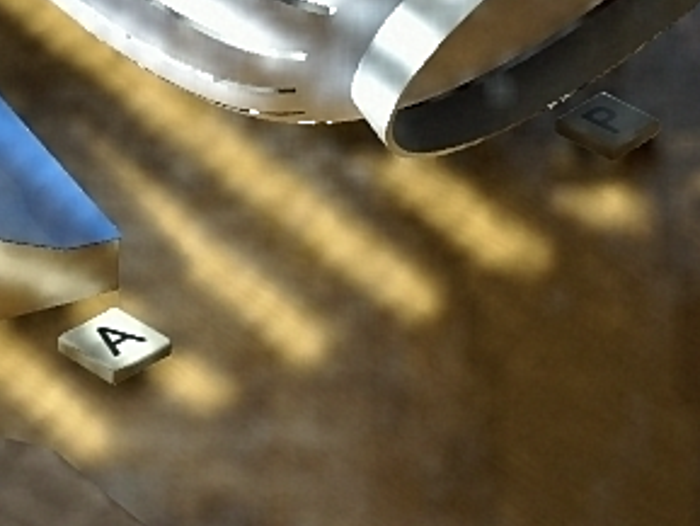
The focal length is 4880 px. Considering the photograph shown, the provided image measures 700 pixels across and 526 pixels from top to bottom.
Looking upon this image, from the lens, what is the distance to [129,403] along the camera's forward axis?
1.072m

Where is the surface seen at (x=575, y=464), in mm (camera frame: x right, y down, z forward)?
(49, 44, 1063)

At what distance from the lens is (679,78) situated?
119.8 centimetres

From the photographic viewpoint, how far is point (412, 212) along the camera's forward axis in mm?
1142

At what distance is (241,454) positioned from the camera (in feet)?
3.475

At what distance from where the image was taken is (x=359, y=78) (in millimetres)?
1095

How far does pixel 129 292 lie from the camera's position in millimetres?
1108

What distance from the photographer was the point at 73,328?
1095 mm

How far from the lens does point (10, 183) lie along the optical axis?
111.4 cm

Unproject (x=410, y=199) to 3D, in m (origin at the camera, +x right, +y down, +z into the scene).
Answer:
(0.014, -0.015, 1.146)

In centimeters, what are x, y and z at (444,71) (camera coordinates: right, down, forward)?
(2.2, -4.4, 113.4)

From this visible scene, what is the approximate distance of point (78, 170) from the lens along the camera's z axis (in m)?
1.149
